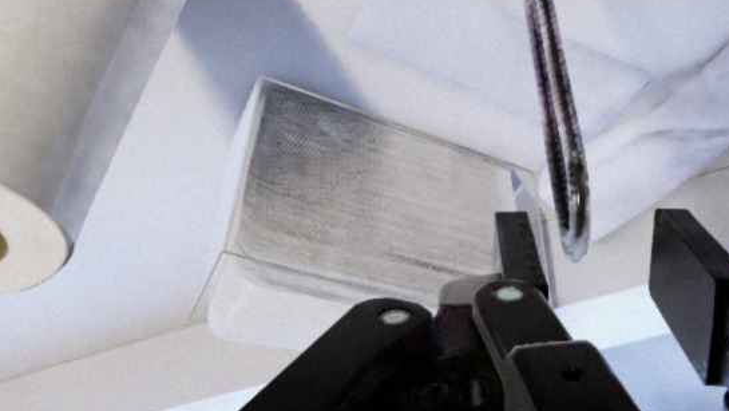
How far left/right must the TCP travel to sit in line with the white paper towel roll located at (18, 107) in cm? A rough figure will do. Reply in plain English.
For the white paper towel roll located at (18, 107): 19 centimetres to the left.
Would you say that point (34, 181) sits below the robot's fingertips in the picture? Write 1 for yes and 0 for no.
0.
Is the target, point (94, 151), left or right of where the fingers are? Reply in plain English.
I'm going with left.
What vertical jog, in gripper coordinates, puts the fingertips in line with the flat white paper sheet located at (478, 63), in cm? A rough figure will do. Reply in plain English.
For the arm to point straight at the flat white paper sheet located at (478, 63), its up/down shift in the gripper's own frame is 4 centimetres down.
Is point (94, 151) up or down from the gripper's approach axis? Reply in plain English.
For pointing at point (94, 151), the required vertical shift in the gripper's frame is down.
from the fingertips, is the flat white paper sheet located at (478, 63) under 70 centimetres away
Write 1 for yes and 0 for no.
1
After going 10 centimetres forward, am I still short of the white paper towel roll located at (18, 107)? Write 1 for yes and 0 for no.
1
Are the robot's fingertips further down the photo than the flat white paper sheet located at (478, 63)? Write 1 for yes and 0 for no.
1.
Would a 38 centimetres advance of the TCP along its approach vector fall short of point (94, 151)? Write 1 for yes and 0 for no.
0
